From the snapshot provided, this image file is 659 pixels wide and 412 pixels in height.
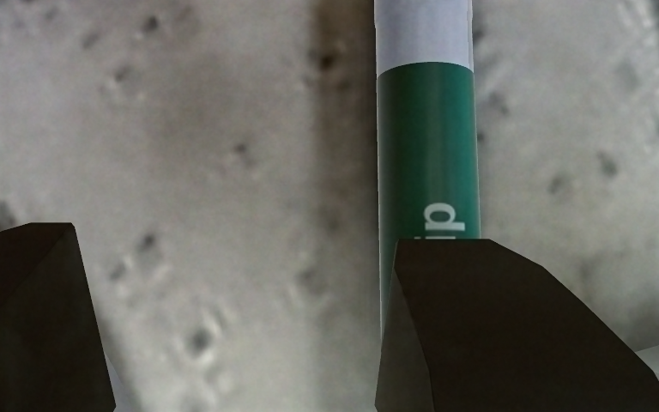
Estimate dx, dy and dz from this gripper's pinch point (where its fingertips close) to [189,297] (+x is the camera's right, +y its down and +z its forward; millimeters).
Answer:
(-16, 5, 46)

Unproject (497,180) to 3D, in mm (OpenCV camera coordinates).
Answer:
(31, -5, 120)

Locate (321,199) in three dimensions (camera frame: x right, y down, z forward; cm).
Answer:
(-0.2, -0.1, 12.2)

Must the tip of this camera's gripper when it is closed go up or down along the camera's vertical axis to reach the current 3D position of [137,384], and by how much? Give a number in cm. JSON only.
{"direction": "down", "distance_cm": 2.1}

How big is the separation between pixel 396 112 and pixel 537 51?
36 millimetres

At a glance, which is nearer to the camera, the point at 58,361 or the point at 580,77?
the point at 58,361

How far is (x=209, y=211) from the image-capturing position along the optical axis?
0.12 metres

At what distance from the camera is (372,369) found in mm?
116

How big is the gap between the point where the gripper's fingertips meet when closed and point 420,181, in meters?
0.04

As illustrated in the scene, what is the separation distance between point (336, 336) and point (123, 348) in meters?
0.04

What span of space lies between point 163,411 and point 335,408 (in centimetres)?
3.1

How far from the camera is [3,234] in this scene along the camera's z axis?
6.5 centimetres

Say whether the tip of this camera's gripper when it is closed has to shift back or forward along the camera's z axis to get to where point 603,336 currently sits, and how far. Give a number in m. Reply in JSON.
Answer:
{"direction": "back", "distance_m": 0.023}

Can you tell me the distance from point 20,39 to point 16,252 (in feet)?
0.28

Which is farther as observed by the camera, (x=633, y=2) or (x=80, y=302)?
(x=633, y=2)

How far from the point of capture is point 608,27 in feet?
0.41

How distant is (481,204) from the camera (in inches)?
4.71

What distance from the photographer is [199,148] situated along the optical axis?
0.408 feet

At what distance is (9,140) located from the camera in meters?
0.13

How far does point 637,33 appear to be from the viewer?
12.3 centimetres

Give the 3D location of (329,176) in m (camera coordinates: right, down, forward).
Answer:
(0.000, -0.006, 0.122)

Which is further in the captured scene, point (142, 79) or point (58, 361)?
point (142, 79)

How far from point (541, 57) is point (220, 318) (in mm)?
79

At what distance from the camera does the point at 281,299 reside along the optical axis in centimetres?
11.9

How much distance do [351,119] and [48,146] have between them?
60 millimetres
